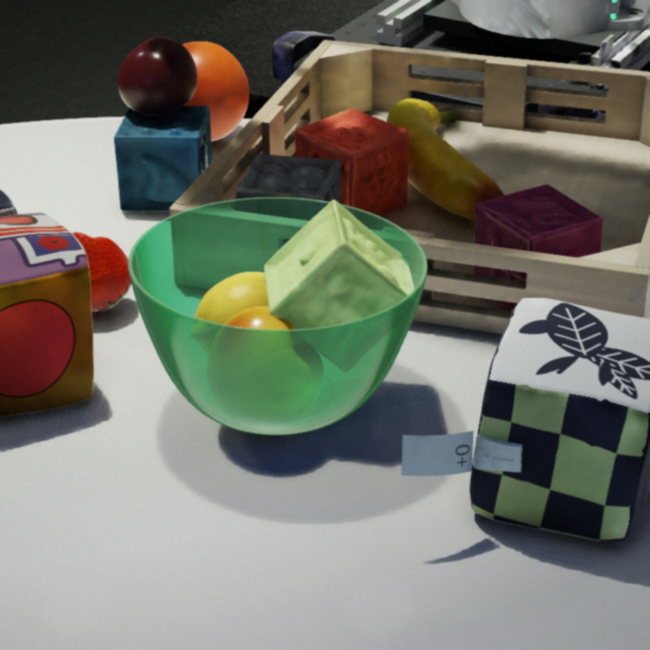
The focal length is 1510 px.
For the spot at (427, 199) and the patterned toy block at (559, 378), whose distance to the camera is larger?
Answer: the spot at (427, 199)
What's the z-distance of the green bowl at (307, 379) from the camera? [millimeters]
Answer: 723 millimetres
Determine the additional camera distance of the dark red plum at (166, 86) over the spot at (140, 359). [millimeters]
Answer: 141 millimetres
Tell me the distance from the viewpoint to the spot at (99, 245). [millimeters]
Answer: 862 millimetres
